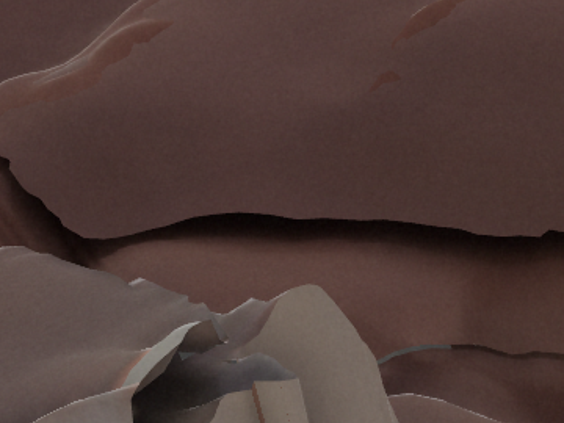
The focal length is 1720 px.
Q1. Straight-line distance, the spot at x=353, y=419 to the spot at x=542, y=412 in metres?
A1. about 0.174 metres

Q2. Quick sanity check: the spot at x=436, y=323 more than 0.25 metres out from the camera?
A2. yep

Q3. How far back from the lens is the spot at x=11, y=27 in metres?
A3. about 0.515 metres

Q4. Nearer to camera: the spot at x=353, y=419, or the spot at x=542, y=412?
A4. the spot at x=353, y=419

Q5. Looking at this photo, is the spot at x=495, y=359 farther from the camera than the spot at x=254, y=310?
A5. yep

Q6. Distance of the spot at x=381, y=36 from camera < 1 metre?
A6. yep

